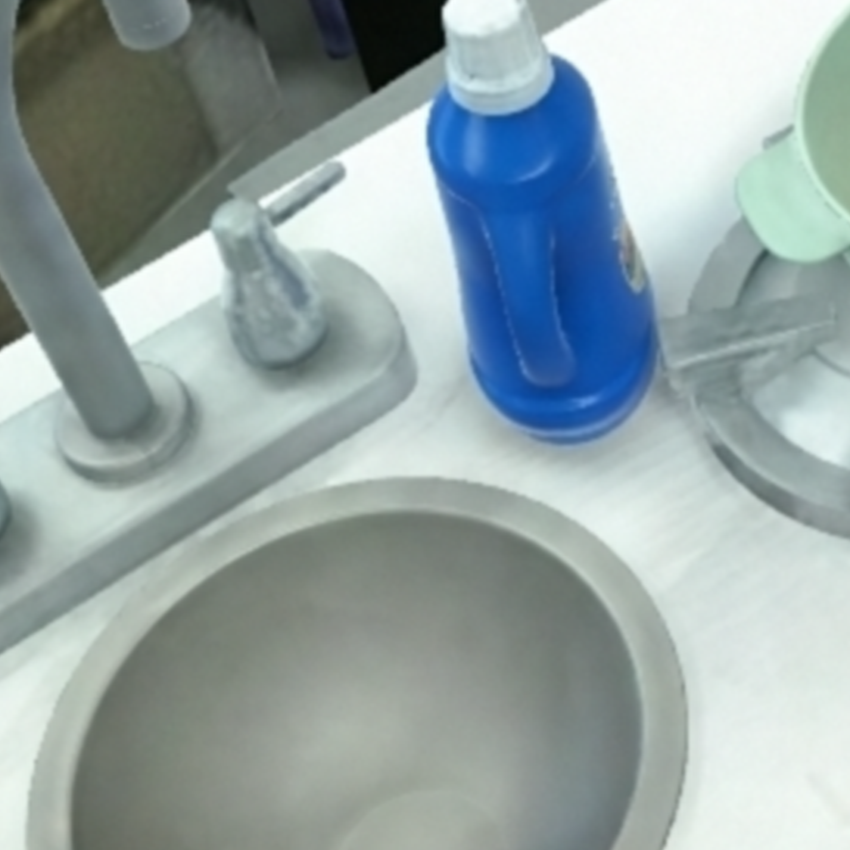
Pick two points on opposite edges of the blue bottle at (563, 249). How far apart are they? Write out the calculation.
Physical size ≈ 4.7 cm
Opposite edges: (458, 276), (631, 233)
Size in pixels = sqrt((631 - 458)^2 + (276 - 233)^2) = 178 px
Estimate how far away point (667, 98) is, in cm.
68.0
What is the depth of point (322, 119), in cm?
197.2
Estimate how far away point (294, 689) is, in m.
0.614
